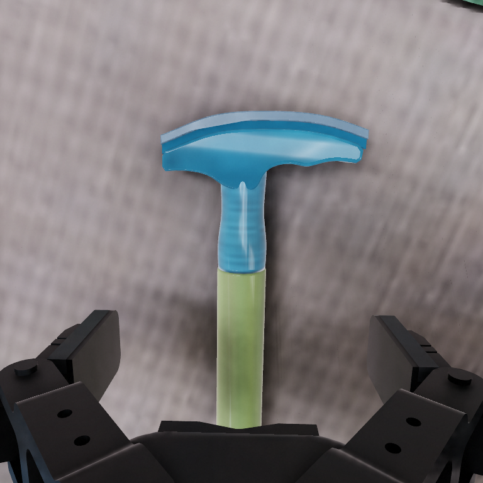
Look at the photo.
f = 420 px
**Question:** Say whether I should move up or down, in my camera's view, to point at pixel (264, 12).
**Answer:** up

**Question:** How much should the hand move in the plane at right angles to the fingers to point right at pixel (22, 127)?
**Answer:** left: 8.9 cm, then up: 7.2 cm

**Question:** what in-plane offset gets the end effector aligned with pixel (16, 94) in the wrist cam view
**Answer:** left: 9.0 cm, then up: 8.5 cm

**Question:** How far is pixel (264, 12) displaced sideways from the gripper fingers?
**Answer:** right: 0.7 cm

